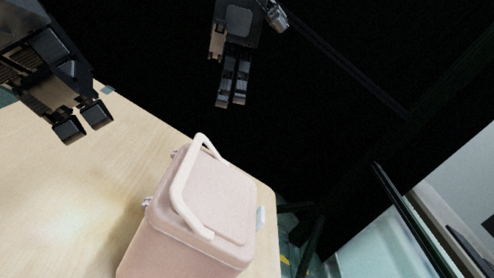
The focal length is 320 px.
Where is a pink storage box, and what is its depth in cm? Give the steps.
Position in the image: (166, 253)
Edges: (144, 200), (250, 262)
Size in pixels = √((250 − 144)² + (262 − 200)²) = 123 px
Actual size ≈ 15.9 cm
Distance from the camera = focal length × actual size ÷ size in pixels = 320 × 15.9 ÷ 123 = 41.4 cm
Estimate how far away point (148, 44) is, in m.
1.663
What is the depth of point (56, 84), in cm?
22.8
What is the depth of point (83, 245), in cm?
44.7
